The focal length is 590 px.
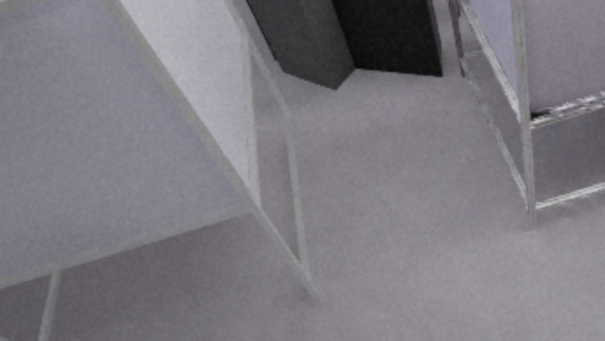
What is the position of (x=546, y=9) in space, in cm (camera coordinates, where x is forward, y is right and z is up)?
(171.4, 74.5, 49.5)

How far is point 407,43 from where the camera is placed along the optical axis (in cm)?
326.9

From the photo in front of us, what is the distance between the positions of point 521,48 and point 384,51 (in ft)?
5.41

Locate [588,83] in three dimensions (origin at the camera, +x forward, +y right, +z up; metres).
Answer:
(1.956, 1.007, 0.309)

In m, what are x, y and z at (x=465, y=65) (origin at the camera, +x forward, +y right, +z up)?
(3.152, 0.897, 0.578)

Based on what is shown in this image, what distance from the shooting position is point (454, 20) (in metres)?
3.01

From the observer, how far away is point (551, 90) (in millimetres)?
1965

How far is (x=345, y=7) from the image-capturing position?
10.753ft

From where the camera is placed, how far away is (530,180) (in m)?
2.31

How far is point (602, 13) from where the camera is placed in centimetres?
173.9

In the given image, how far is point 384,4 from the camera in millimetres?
3123

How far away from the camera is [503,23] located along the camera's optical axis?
6.560 feet

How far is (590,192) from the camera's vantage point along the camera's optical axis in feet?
7.89
